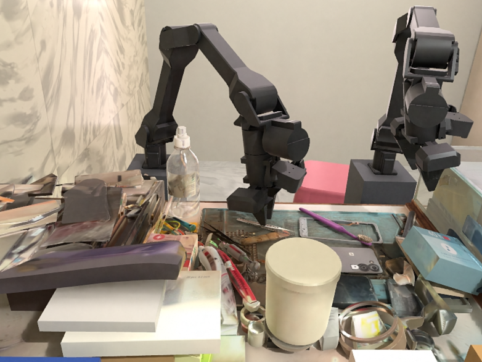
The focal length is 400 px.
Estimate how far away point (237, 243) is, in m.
0.775
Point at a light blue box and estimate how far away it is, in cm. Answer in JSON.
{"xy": [441, 254], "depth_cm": 62.5}
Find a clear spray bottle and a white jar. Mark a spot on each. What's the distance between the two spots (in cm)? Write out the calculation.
Clear spray bottle: pixel (183, 174), depth ~ 80.3 cm
White jar: pixel (310, 283), depth ~ 47.8 cm
Gap in the image plane ~ 23.7 cm
Depth gap = 80.3 - 47.8 = 32.5 cm
Straight-line distance = sqrt(gap in the image plane**2 + depth gap**2) = sqrt(23.7**2 + 32.5**2) = 40.2 cm
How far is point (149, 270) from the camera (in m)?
0.540
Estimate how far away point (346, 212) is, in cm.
89.0
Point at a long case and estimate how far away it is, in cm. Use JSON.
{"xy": [122, 268], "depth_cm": 53.1}
